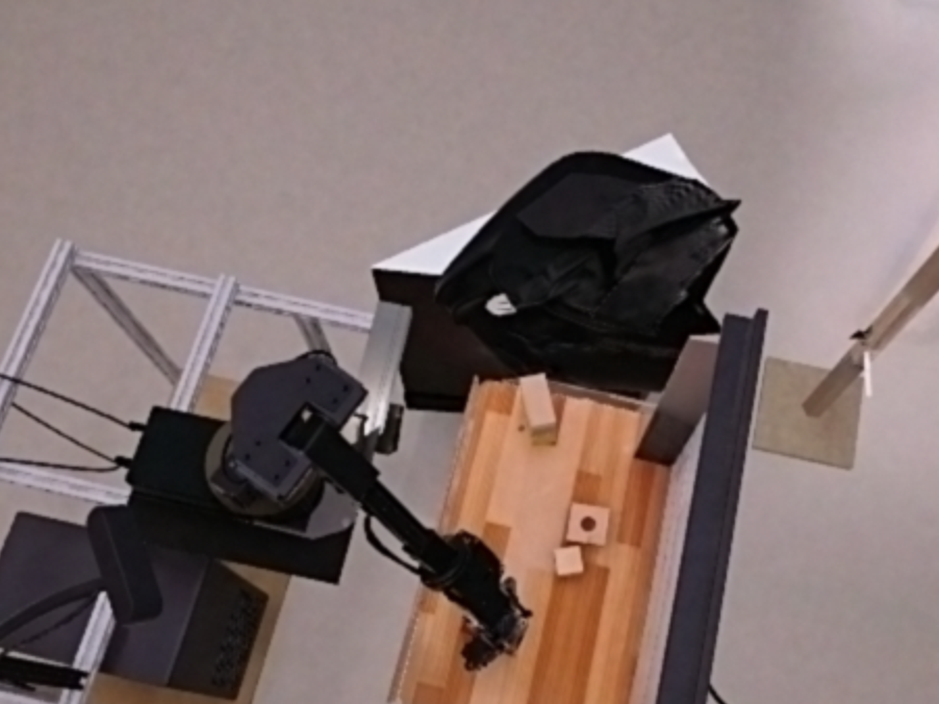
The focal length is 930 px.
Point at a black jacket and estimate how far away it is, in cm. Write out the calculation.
Position in the image: (523, 286)
Opposite edges: (464, 246), (707, 290)
Apparent size = sqrt((707 - 464)**2 + (290 - 246)**2) = 247 px
True size ~ 31.8 cm
Depth = focal length * true size / apparent size = 930 * 31.8 / 247 = 119.7 cm
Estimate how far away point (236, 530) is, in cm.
102.3
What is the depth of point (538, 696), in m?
1.014
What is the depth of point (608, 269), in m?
1.183
